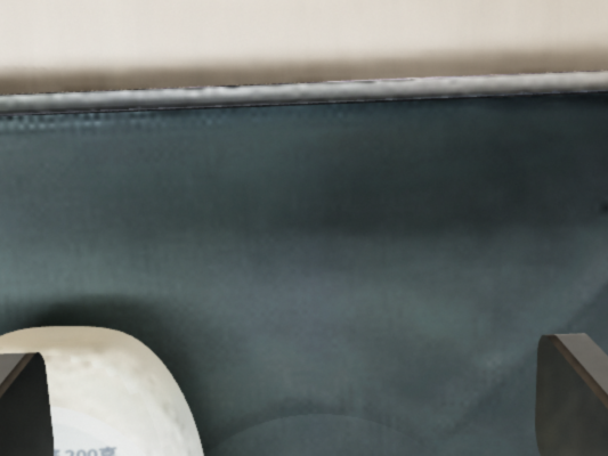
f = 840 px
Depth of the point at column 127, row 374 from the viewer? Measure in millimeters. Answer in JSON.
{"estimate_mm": 199}
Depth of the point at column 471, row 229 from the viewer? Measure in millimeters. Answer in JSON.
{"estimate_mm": 226}
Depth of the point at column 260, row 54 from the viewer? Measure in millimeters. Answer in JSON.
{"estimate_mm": 220}
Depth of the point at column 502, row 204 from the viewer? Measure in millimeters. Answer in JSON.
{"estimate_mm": 224}
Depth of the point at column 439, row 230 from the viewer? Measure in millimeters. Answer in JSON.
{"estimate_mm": 226}
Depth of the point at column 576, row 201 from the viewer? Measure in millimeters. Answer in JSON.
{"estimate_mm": 224}
